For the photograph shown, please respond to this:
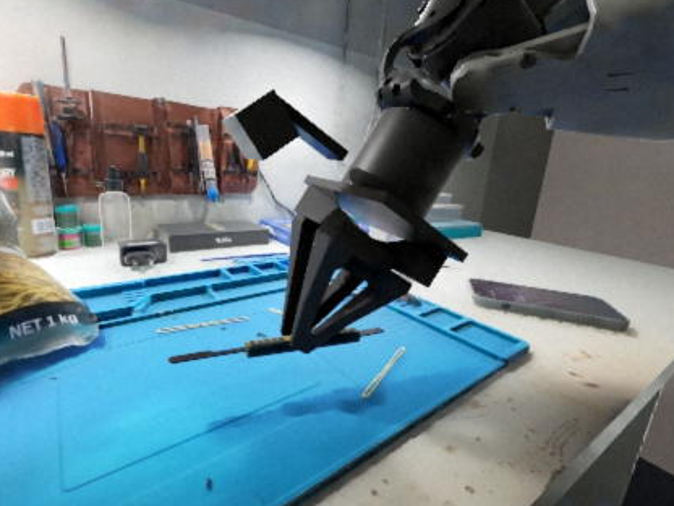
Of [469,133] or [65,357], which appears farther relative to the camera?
[65,357]

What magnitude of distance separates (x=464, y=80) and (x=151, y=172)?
0.502 m

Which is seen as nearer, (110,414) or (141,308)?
(110,414)

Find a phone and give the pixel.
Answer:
(522, 297)

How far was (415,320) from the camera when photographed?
0.350 m

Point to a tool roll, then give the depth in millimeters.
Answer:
(86, 112), 457 millimeters

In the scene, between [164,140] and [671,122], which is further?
[164,140]

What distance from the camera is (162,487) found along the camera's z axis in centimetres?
15.2

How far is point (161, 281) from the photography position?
369 millimetres

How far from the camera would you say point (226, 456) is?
172 mm

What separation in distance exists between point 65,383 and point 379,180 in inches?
9.19

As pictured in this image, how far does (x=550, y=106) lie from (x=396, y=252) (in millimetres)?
115

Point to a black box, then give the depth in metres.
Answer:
(222, 244), 0.544 metres

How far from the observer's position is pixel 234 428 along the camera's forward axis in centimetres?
19.0

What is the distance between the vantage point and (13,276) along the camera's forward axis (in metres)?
0.220

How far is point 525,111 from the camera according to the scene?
20.5 centimetres

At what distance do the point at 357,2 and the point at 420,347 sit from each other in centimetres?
72.0

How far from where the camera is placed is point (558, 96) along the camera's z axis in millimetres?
195

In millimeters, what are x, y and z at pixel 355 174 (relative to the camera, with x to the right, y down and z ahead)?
(9, -46, 201)

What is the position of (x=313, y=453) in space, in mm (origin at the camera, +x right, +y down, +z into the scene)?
(-14, 105, 182)
